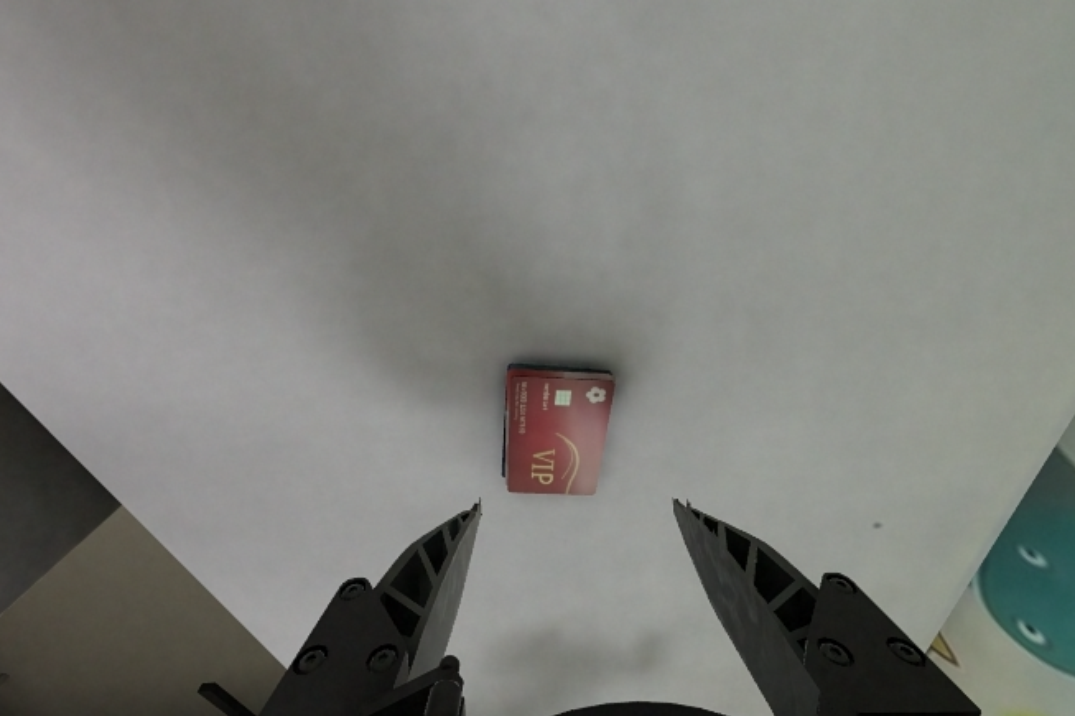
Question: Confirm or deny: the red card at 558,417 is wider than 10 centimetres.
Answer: no

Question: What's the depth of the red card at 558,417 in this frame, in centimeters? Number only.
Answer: 21.1

